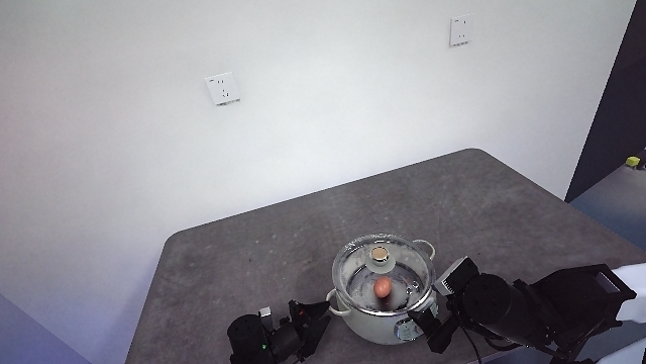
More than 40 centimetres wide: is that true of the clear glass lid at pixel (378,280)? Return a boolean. false
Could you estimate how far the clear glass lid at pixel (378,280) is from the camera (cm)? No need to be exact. around 65 centimetres
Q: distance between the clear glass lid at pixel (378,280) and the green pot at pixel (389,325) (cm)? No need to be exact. around 9 centimetres
